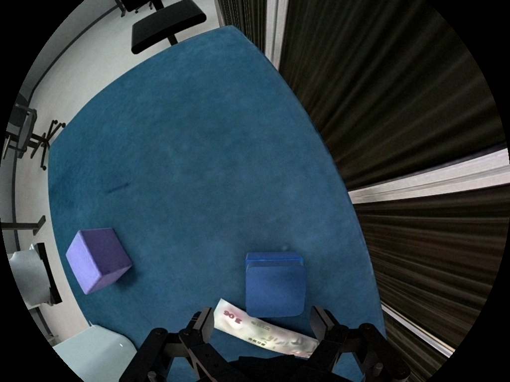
how to center the jaws on the purple cube block at <98, 269>? left or right, up or down, how much
(Unit: cm)
left 19.7 centimeters, then up 1.6 centimeters

Of the blue block at <277, 290> and the surface at <234, 315>, which is nearer to your fingertips?
the blue block at <277, 290>

Is the surface at <234, 211> less than 6 centimeters away from the gripper tips or not? Answer yes or no.
no

Is the white toothpaste tube at <229, 313> on the left or right of the gripper as seen in the photo?
left

Compute the up-down displacement of the surface at <300, 251> from the gripper's pointing axis in the gripper's frame. (Unit: cm)
up 4.3 centimeters

For alignment with the surface at <300, 251>, what lateral step should the arm take, in cm?
right 5.1 centimeters

